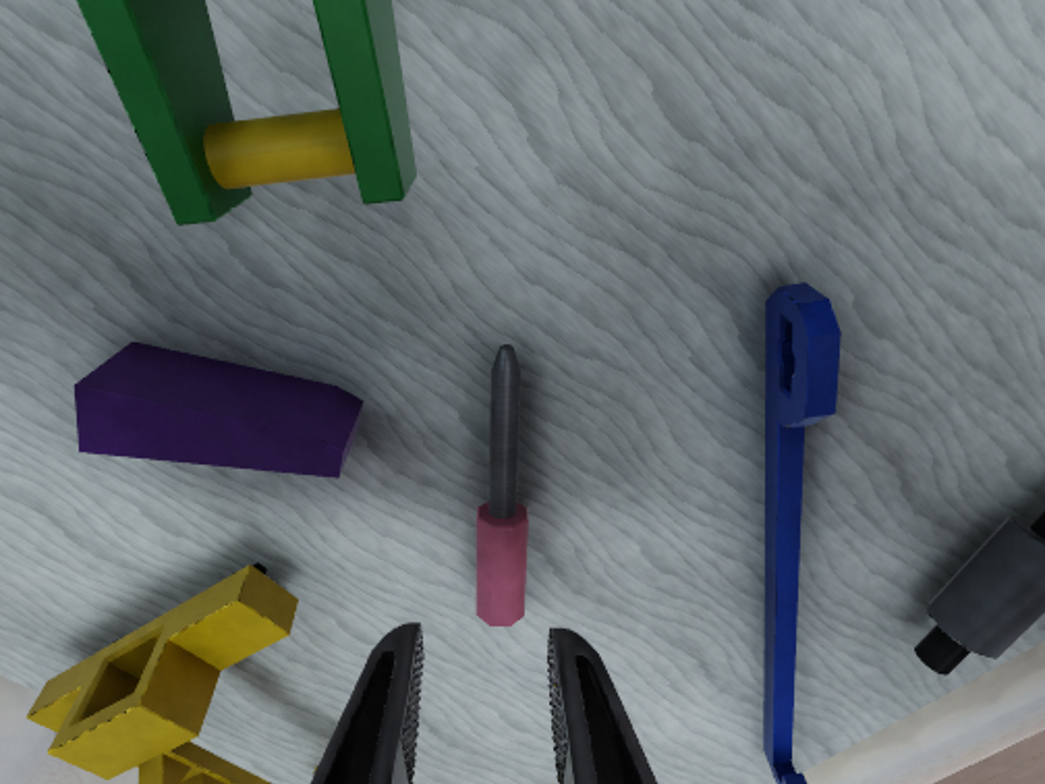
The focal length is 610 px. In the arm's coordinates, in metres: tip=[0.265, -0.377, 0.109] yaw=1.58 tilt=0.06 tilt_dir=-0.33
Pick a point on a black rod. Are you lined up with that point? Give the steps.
Black rod: at (996, 604)
Spot straight below the gripper: (487, 546)
Error right in the image ≈ 0.128 m
Error up in the image ≈ -0.013 m
Image right, in the arm's axes = (cos(yaw), sin(yaw)) = (cos(1.58), sin(1.58)) = (-0.009, 1.000)
Image up, in the arm's axes = (-sin(yaw), cos(yaw)) = (-1.000, -0.009)
Move = error right × image right + error up × image up = 0.128 × (-0.009, 1.000) + (-0.013) × (-1.000, -0.009) = (0.012, 0.128) m
New position = tip + move = (0.265, -0.377) + (0.012, 0.128) = (0.277, -0.249) m
Length of the move = √(0.012² + 0.128²) = 0.129 m
Lined up (within 0.02 m)? 0.129 ≥ 0.02, so no
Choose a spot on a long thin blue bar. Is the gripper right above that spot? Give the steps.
Long thin blue bar: at (815, 347)
Spot straight below the gripper: (487, 546)
Error right in the image ≈ 0.063 m
Error up in the image ≈ 0.059 m
Image right, in the arm's axes = (cos(yaw), sin(yaw)) = (cos(1.58), sin(1.58)) = (-0.009, 1.000)
Image up, in the arm's axes = (-sin(yaw), cos(yaw)) = (-1.000, -0.009)
Move = error right × image right + error up × image up = 0.063 × (-0.009, 1.000) + 0.059 × (-1.000, -0.009) = (-0.060, 0.062) m
New position = tip + move = (0.265, -0.377) + (-0.060, 0.062) = (0.205, -0.315) m
Length of the move = √((-0.060)² + 0.062²) = 0.086 m
Lined up (within 0.02 m)? 0.086 ≥ 0.02, so no
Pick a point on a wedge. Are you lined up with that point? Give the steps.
Wedge: at (258, 420)
Spot straight below the gripper: (487, 546)
Error right in the image ≈ -0.048 m
Error up in the image ≈ 0.041 m
Image right, in the arm's axes = (cos(yaw), sin(yaw)) = (cos(1.58), sin(1.58)) = (-0.009, 1.000)
Image up, in the arm's axes = (-sin(yaw), cos(yaw)) = (-1.000, -0.009)
Move = error right × image right + error up × image up = -0.048 × (-0.009, 1.000) + 0.041 × (-1.000, -0.009) = (-0.041, -0.048) m
New position = tip + move = (0.265, -0.377) + (-0.041, -0.048) = (0.224, -0.425) m
Length of the move = √((-0.041)² + (-0.048)²) = 0.063 m
Lined up (within 0.02 m)? 0.063 ≥ 0.02, so no
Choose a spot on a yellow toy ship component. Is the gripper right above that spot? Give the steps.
Yellow toy ship component: at (127, 720)
Spot straight below the gripper: (487, 546)
Error right in the image ≈ -0.084 m
Error up in the image ≈ -0.030 m
Image right, in the arm's axes = (cos(yaw), sin(yaw)) = (cos(1.58), sin(1.58)) = (-0.009, 1.000)
Image up, in the arm's axes = (-sin(yaw), cos(yaw)) = (-1.000, -0.009)
Move = error right × image right + error up × image up = -0.084 × (-0.009, 1.000) + (-0.030) × (-1.000, -0.009) = (0.031, -0.084) m
New position = tip + move = (0.265, -0.377) + (0.031, -0.084) = (0.296, -0.461) m
Length of the move = √(0.031² + (-0.084)²) = 0.090 m
Lined up (within 0.02 m)? 0.090 ≥ 0.02, so no
